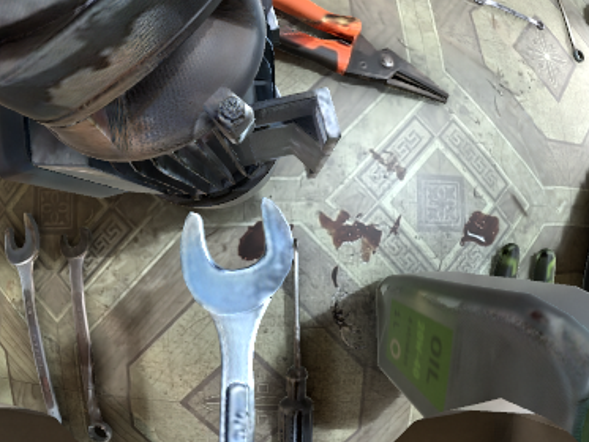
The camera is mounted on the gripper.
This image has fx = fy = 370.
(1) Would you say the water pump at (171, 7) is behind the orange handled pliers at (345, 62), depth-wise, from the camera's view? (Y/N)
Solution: N.
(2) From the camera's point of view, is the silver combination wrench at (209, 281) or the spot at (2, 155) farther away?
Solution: Of the spot at (2, 155) and the silver combination wrench at (209, 281), the more distant from the viewpoint is the spot at (2, 155).
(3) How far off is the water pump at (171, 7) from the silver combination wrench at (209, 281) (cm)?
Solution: Measured point to point, the silver combination wrench at (209, 281) and the water pump at (171, 7) are 6.9 cm apart.
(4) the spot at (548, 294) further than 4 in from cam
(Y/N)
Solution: Y.
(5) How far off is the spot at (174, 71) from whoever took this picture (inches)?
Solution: The range from the camera to the spot at (174, 71) is 4.1 in.
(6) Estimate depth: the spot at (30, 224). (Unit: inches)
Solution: The spot at (30, 224) appears at a camera distance of 10.6 in.
